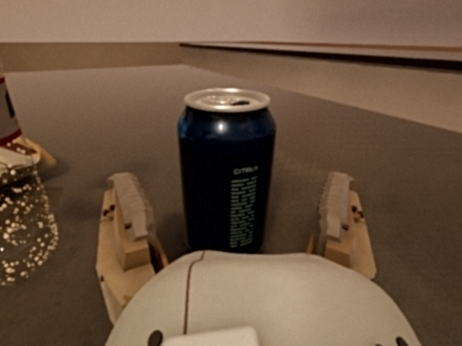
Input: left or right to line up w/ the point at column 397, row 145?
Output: right
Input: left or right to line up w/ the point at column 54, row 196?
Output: left
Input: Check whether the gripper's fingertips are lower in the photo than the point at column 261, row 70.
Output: yes
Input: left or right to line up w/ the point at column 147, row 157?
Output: left
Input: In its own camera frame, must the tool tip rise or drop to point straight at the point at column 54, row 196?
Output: down
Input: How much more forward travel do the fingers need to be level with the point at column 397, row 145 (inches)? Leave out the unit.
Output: 9.0
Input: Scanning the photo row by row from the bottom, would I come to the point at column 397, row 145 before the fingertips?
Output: no
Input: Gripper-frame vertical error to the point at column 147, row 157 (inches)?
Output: 2.4 down
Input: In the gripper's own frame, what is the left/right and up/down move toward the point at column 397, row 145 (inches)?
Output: 10.9 right, 2.5 down
